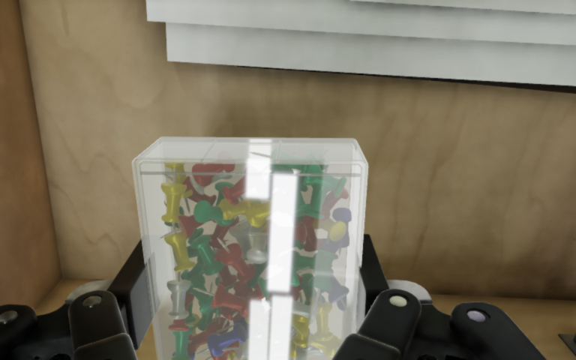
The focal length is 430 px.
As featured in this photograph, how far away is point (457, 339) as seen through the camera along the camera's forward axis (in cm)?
10.8

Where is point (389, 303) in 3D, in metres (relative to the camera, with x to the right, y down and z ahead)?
(0.027, 0.032, 0.112)

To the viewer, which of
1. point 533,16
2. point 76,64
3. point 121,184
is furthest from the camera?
point 121,184

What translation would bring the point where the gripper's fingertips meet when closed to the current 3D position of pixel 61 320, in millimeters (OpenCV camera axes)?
(-49, 11, -52)

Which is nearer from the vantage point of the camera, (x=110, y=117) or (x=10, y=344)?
(x=10, y=344)

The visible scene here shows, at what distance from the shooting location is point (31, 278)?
0.224 meters

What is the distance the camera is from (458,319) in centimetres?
10.6

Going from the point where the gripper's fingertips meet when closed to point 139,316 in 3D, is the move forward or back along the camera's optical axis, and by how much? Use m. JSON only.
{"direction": "back", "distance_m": 0.037}

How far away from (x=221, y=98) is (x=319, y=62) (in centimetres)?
5.4

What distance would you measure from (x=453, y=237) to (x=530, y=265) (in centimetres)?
5.2

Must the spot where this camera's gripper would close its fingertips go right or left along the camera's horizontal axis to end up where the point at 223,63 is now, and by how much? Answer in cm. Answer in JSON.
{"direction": "left", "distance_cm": 1.9}

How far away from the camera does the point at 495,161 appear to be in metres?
0.232

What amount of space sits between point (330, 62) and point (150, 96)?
9.2 cm

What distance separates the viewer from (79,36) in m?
0.208

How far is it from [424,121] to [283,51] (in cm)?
8.3

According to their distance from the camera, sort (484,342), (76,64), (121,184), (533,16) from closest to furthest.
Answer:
(484,342)
(533,16)
(76,64)
(121,184)

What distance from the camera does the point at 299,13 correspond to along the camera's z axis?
18.9 cm

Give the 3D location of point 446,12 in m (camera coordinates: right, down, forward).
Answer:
(0.070, -0.074, 0.189)

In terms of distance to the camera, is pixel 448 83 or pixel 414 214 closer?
pixel 448 83

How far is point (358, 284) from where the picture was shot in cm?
13.5

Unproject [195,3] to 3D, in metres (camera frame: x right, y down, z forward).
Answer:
(-0.040, -0.077, 0.188)

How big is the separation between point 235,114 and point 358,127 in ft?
0.212

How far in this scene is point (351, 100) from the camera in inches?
8.64

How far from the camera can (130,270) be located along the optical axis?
5.20 inches

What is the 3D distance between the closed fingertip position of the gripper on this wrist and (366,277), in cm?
5.1

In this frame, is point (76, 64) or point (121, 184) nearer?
point (76, 64)
